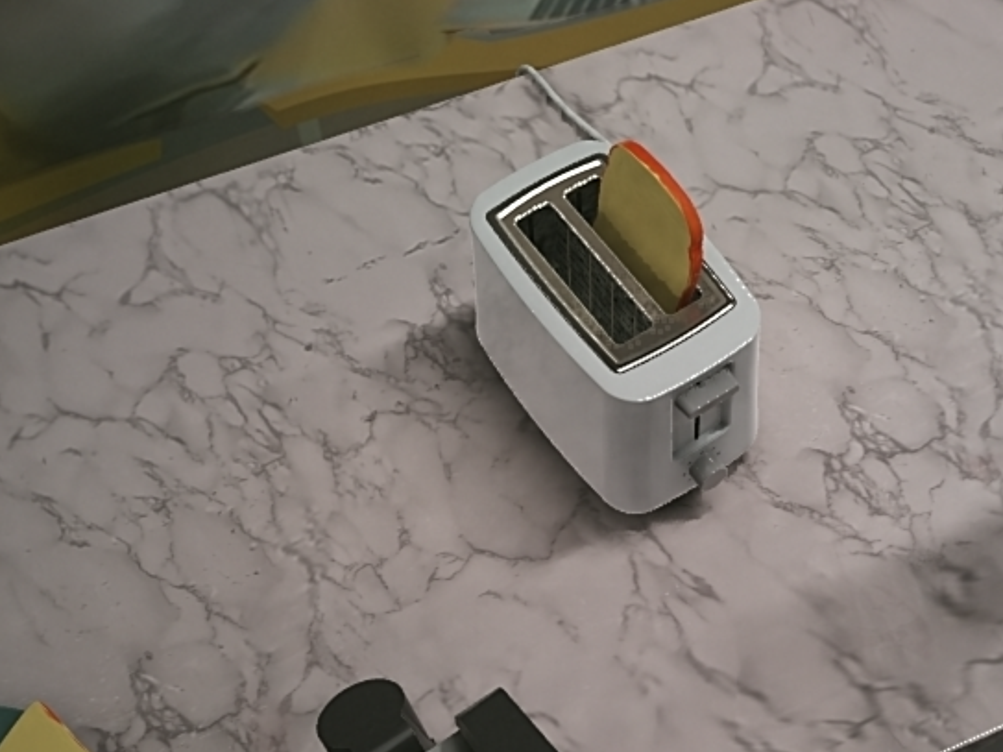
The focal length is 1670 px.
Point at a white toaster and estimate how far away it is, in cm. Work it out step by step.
Pixel: (638, 403)
Opposite edges: (508, 177), (727, 470)
Apparent size = sqrt((727 - 508)^2 + (470 - 177)^2) = 366 px
True size: about 26.9 cm
Distance from the camera = focal length * true size / apparent size = 1670 * 26.9 / 366 = 122.7 cm
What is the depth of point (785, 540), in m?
1.25
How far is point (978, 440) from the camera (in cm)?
129.4
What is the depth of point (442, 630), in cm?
121.1
